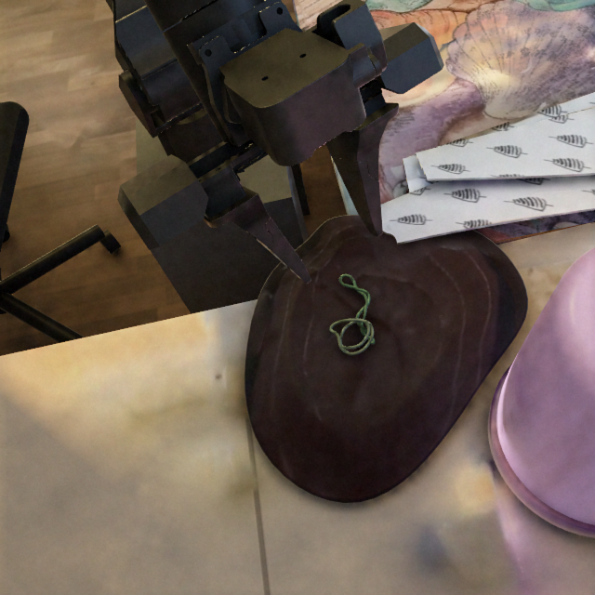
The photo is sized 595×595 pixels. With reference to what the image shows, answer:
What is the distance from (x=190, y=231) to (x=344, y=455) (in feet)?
0.868

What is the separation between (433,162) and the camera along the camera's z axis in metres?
0.489

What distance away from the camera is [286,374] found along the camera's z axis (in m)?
0.425

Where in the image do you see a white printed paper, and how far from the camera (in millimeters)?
[554,139], 486 millimeters

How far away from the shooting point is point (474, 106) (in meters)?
0.557

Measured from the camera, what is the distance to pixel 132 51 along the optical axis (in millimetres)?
437

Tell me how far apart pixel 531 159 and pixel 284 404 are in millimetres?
264

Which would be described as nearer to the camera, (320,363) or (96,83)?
(320,363)

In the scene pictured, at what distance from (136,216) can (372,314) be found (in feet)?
0.644

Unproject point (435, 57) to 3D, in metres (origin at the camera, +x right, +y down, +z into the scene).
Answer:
(0.073, -0.127, 0.328)

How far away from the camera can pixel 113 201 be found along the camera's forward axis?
1.553 metres

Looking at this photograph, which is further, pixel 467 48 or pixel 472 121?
pixel 467 48

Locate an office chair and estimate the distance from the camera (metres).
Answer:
(62, 333), 1.262 metres

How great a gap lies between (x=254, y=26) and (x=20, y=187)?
4.980ft

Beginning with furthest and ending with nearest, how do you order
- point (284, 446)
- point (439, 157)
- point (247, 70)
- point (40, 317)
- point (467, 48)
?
point (40, 317) > point (467, 48) > point (439, 157) > point (284, 446) > point (247, 70)

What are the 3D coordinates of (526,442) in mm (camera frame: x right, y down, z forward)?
(120, 76, 326)

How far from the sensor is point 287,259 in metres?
0.357

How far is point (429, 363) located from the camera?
413 millimetres

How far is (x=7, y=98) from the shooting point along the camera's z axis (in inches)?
71.80
